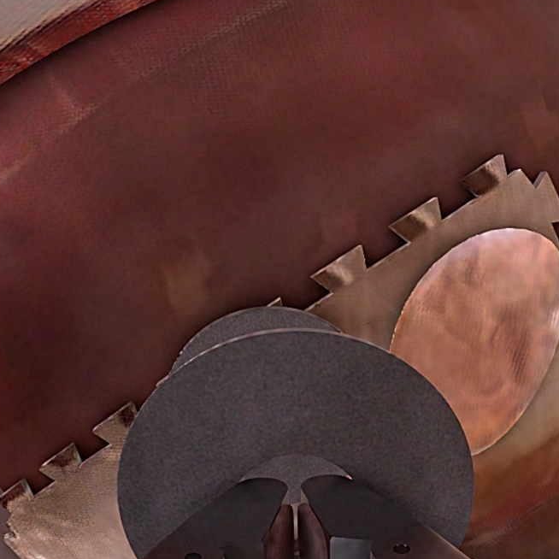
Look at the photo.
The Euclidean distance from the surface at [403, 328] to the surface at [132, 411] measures 7.8 inches.
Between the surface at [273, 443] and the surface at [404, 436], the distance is 2.0 inches.
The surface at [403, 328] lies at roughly 11.5 inches from the camera.
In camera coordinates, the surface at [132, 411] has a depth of 11.7 inches.
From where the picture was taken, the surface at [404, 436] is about 6.3 inches away.
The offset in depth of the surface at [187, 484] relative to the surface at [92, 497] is -5.6 inches.
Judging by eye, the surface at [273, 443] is 6.3 inches from the camera.
